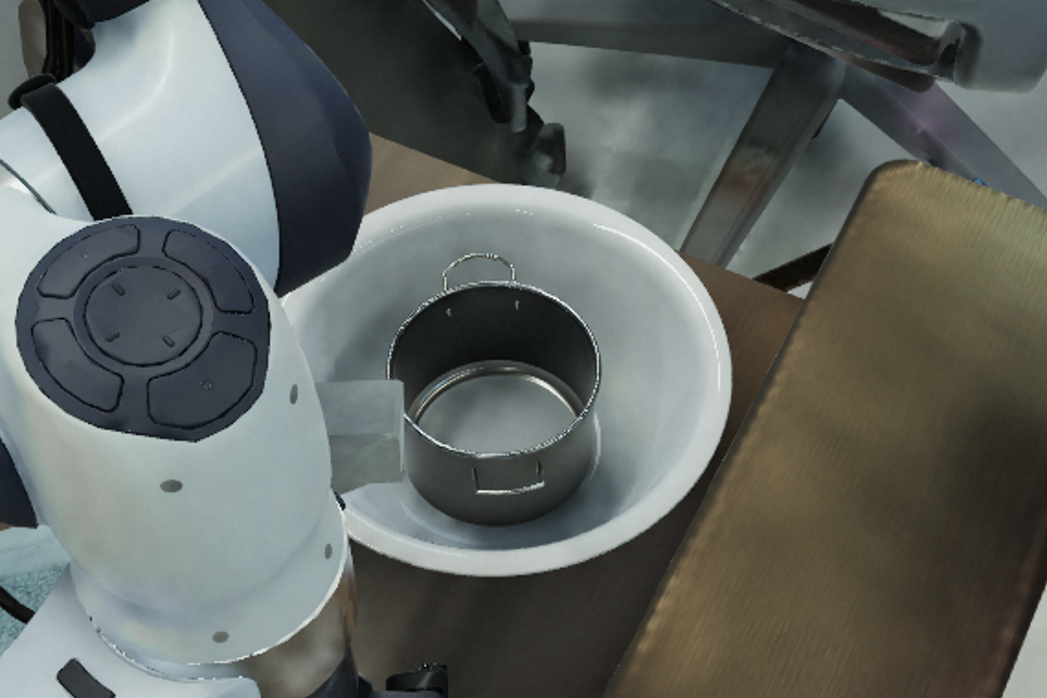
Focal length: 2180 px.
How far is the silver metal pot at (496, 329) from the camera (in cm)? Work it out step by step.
True size ≈ 10.9 cm
Edges: (423, 497), (564, 303)
Apparent size = √((564 - 423)² + (497 - 303)²) = 240 px
Distance from the camera = focal length · true size / apparent size = 2180 · 10.9 / 240 = 99.0 cm
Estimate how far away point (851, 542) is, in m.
0.872
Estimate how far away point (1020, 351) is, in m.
0.929
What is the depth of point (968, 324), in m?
0.934
